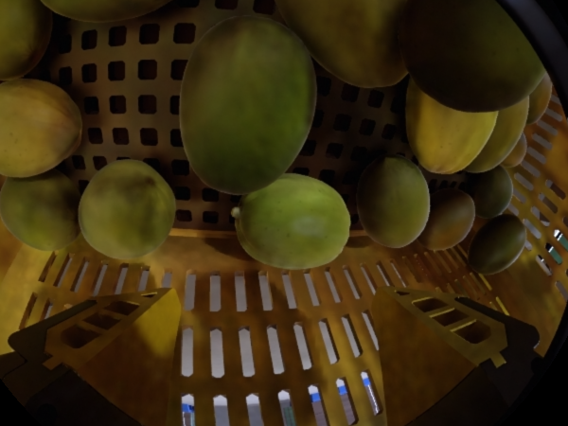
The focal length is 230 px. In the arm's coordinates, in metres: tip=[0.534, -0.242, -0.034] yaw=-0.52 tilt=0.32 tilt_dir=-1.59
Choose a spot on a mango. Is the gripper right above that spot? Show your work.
Mango: pixel (126, 215)
Where the gripper would land: (267, 250)
Offset right in the picture ≈ -0.064 m
Offset up in the picture ≈ 0.025 m
Picture right, in the arm's axes = (cos(yaw), sin(yaw)) = (cos(-0.52), sin(-0.52)) = (0.868, -0.497)
Picture up, in the arm's axes = (-sin(yaw), cos(yaw)) = (0.497, 0.868)
Move = offset right × picture right + offset up × picture up = -0.064 × (0.868, -0.497) + 0.025 × (0.497, 0.868) = (-0.043, 0.054) m
New position = tip + move = (0.534, -0.242) + (-0.043, 0.054) = (0.491, -0.188) m
Length of the move = √((-0.043)² + 0.054²) = 0.069 m
Lined up (within 0.02 m)? 0.069 ≥ 0.02, so no
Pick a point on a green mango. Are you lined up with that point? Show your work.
Green mango: pixel (291, 238)
Where the gripper would land: (267, 250)
Offset right in the picture ≈ 0.011 m
Offset up in the picture ≈ 0.009 m
Picture right, in the arm's axes = (cos(yaw), sin(yaw)) = (cos(-0.52), sin(-0.52)) = (0.868, -0.497)
Picture up, in the arm's axes = (-sin(yaw), cos(yaw)) = (0.497, 0.868)
Move = offset right × picture right + offset up × picture up = 0.011 × (0.868, -0.497) + 0.009 × (0.497, 0.868) = (0.014, 0.002) m
New position = tip + move = (0.534, -0.242) + (0.014, 0.002) = (0.548, -0.240) m
Length of the move = √(0.014² + 0.002²) = 0.014 m
Lined up (within 0.02 m)? 0.014 < 0.02, so yes
